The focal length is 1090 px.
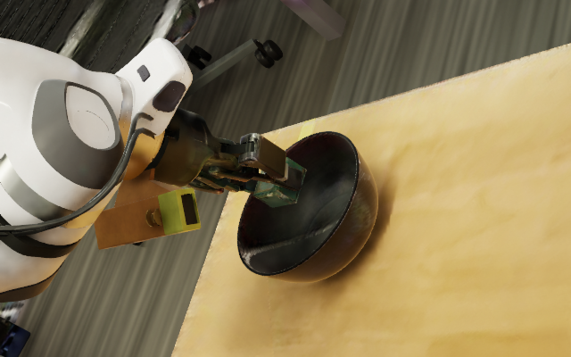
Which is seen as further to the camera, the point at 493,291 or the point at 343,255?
the point at 343,255

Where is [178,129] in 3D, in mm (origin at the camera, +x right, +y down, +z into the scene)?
(-97, -44, 993)

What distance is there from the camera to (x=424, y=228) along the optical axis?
41.69 inches

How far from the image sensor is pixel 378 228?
3.639 feet

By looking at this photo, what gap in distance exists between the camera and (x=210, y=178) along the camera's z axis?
3.496 ft

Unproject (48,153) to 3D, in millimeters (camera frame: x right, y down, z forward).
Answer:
(-181, -19, 834)

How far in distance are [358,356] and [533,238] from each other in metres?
0.20

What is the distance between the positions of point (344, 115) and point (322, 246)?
25.3cm

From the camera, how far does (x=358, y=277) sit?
109.2 centimetres

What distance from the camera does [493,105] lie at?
1079 mm

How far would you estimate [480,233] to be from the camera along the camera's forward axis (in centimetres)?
99.9

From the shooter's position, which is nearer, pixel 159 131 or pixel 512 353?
pixel 512 353

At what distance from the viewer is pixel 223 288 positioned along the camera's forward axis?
125.5 cm

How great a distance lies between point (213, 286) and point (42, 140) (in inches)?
18.66

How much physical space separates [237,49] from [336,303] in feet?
6.43

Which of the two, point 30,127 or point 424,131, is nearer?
point 30,127

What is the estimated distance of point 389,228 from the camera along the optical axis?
1.10 metres
